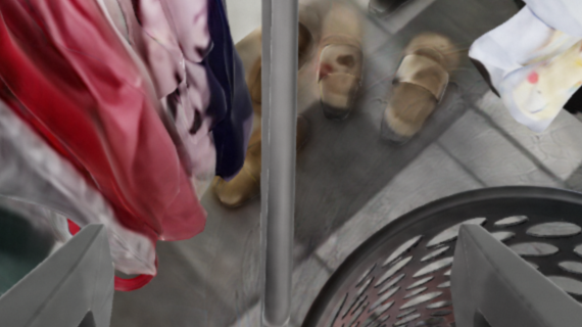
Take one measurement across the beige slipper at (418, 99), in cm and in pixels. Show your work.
Real span ~ 8.3 cm
Endpoints: (393, 87), (434, 108)
Apparent span = sqrt((434 - 393)**2 + (108 - 87)**2) = 46 px
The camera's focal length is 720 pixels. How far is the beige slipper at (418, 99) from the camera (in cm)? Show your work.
Distance from the camera = focal length * real span / apparent span = 720 * 8.3 / 46 = 129.9 cm
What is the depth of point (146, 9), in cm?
50.5
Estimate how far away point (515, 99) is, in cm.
65.8
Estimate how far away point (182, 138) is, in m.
0.667
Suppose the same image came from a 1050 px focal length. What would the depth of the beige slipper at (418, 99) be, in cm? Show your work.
Distance from the camera = focal length * real span / apparent span = 1050 * 8.3 / 46 = 189.5 cm
